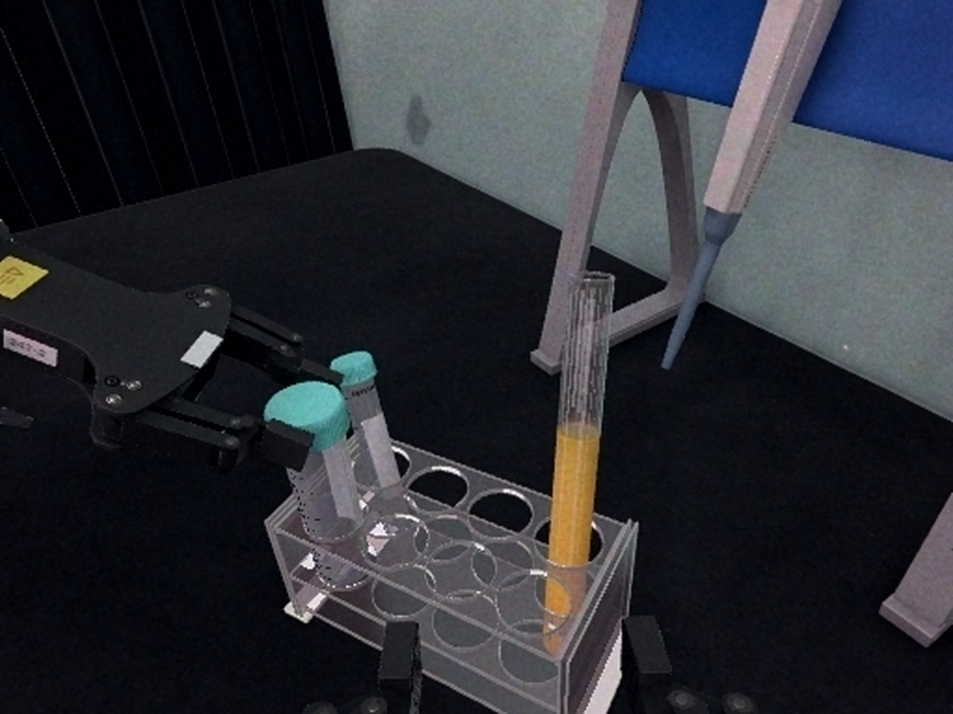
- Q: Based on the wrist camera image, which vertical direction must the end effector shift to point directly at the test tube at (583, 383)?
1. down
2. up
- 2
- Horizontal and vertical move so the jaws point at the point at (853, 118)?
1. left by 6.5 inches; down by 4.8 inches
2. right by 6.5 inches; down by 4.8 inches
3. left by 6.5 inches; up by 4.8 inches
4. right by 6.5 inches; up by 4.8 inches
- 4
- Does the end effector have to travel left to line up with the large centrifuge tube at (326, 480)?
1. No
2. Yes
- 2
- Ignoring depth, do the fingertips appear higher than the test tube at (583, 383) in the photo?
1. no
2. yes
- 1
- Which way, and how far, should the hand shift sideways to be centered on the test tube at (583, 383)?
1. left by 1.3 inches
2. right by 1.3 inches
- 2
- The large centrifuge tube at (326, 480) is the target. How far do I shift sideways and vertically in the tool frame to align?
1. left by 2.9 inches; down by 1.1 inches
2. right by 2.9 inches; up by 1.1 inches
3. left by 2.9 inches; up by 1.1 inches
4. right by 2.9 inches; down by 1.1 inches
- 1
